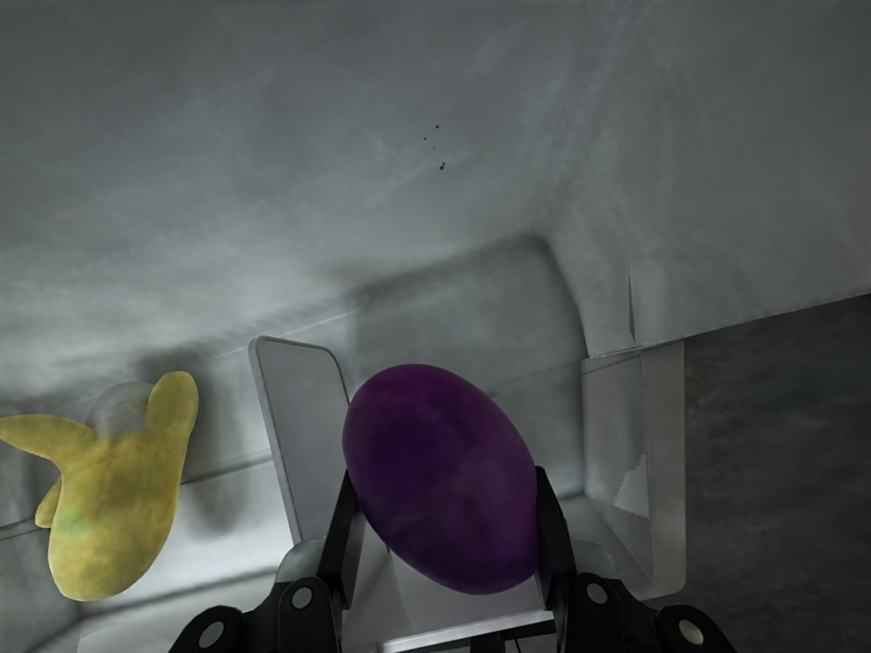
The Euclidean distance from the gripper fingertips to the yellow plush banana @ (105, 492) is 19.5 cm.
